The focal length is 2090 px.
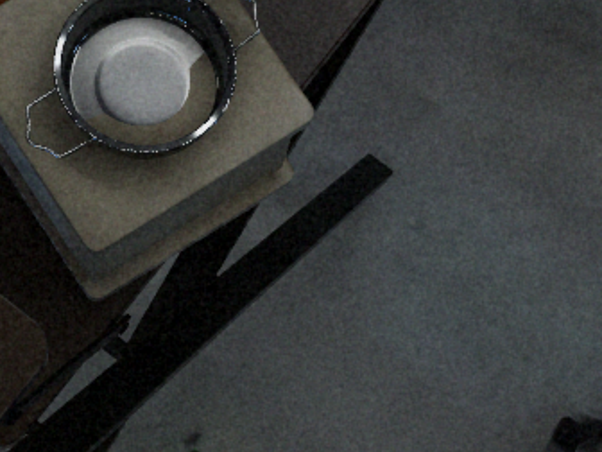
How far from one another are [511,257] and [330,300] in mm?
180

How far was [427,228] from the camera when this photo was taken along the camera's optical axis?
78.90 inches

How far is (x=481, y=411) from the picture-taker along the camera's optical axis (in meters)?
1.960

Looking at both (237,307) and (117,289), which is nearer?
(117,289)

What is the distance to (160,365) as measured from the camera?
1.358 m

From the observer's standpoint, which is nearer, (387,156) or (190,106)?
(190,106)

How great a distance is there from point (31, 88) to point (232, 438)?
83.7 cm

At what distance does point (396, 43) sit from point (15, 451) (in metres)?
0.977

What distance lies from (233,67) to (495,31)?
3.216 ft

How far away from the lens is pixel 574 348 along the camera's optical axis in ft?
6.519

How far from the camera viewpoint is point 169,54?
45.35 inches

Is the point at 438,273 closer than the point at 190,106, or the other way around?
the point at 190,106

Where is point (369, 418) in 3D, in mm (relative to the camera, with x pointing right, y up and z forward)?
(64, -178, 1946)

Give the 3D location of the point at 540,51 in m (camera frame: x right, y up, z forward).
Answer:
(0.236, 0.173, 2.068)

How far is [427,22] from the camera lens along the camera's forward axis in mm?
2064

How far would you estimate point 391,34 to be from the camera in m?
2.056

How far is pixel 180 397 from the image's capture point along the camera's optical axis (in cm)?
193.2

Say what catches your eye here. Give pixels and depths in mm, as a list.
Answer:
- silver pot (131, 26): 1154 mm
